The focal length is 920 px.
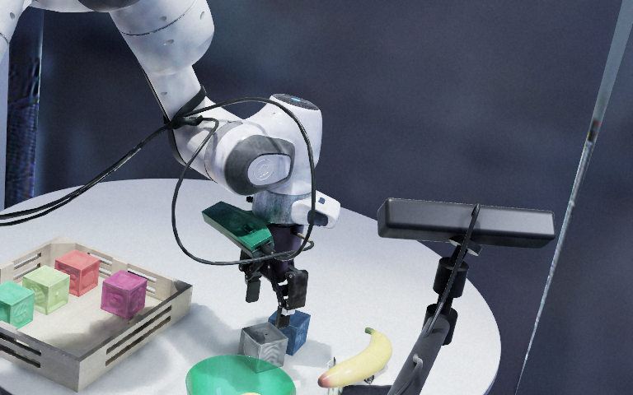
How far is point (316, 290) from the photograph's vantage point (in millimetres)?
1739

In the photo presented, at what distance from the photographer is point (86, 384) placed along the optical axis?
52.91 inches

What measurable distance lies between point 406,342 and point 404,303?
0.475ft

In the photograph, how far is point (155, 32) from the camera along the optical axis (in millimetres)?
1075

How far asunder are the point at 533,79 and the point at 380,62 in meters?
0.356

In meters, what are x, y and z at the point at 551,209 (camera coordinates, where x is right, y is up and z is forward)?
(0.534, -0.027, 2.100)

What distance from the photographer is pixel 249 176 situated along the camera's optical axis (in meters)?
1.240

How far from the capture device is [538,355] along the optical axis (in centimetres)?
220.9

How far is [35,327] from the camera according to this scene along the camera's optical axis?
4.783 feet

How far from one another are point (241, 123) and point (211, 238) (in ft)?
2.088

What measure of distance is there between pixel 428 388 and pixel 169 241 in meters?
0.620

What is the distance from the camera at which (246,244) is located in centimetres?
127.4

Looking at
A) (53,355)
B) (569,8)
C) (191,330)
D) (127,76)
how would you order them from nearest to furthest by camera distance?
1. (53,355)
2. (191,330)
3. (569,8)
4. (127,76)

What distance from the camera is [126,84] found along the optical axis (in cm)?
245.6

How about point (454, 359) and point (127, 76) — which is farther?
point (127, 76)

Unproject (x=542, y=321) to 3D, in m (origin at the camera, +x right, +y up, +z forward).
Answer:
(0.533, -0.292, 2.180)

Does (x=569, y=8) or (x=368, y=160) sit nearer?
(x=569, y=8)
